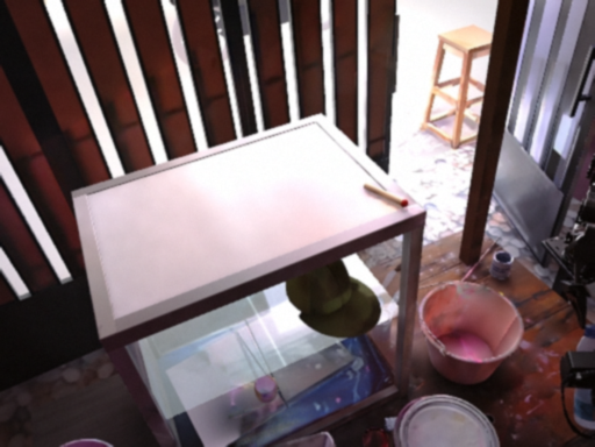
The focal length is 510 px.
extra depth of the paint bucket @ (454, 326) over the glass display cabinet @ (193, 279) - 0.6 m.
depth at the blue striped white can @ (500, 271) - 1.5 m.
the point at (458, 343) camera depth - 1.4 m.
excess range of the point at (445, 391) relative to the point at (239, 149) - 0.2 m.
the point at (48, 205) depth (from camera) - 1.8 m.
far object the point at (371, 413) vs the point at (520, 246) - The point at (520, 246).
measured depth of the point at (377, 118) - 2.3 m.
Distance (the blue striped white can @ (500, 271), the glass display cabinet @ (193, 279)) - 1.0 m.
